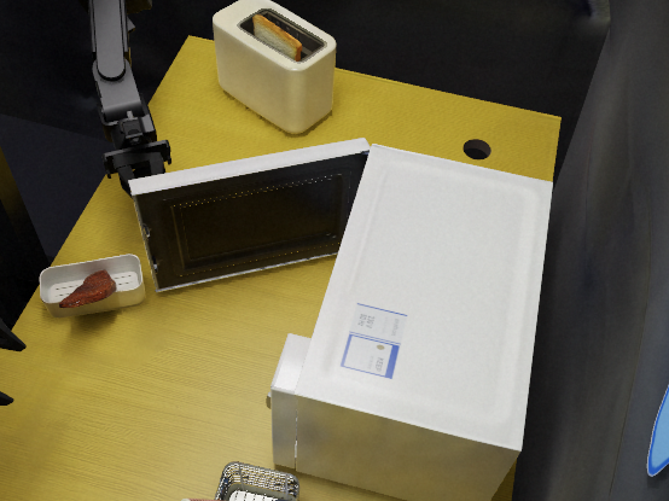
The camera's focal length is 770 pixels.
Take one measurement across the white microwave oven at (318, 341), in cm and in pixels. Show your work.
Real size ~ 47.9 cm
Endpoints: (289, 467), (365, 140)
Size in pixels = sqrt((365 - 289)**2 + (467 - 140)**2) = 336 px
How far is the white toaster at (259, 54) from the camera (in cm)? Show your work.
Real size ~ 25.9 cm
Endpoints: (212, 26), (333, 98)
Size in pixels = sqrt((333 - 212)**2 + (98 - 26)**2) = 141 px
Distance from the camera = focal length * real size / size in pixels = 770 * 25.9 / 141 = 141.4 cm
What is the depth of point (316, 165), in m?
1.130
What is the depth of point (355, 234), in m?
1.039
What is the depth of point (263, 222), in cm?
120.7
